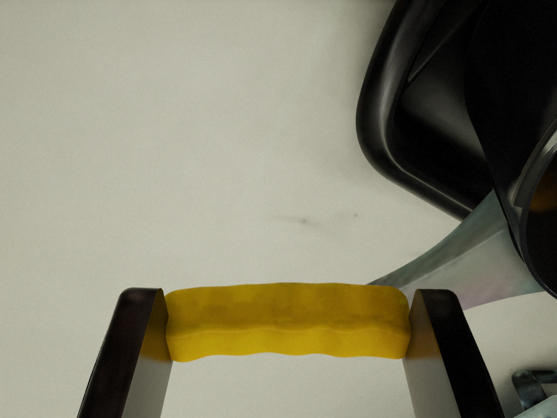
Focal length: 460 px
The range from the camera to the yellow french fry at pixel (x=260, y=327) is 3.6 inches.
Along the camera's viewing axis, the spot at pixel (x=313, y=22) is 6.7 inches out.
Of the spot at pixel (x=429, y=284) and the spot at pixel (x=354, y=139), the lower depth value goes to the spot at pixel (x=429, y=284).
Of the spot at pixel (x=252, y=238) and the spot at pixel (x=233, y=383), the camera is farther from the spot at pixel (x=233, y=383).
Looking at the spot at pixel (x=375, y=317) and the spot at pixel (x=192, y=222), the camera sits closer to the spot at pixel (x=375, y=317).
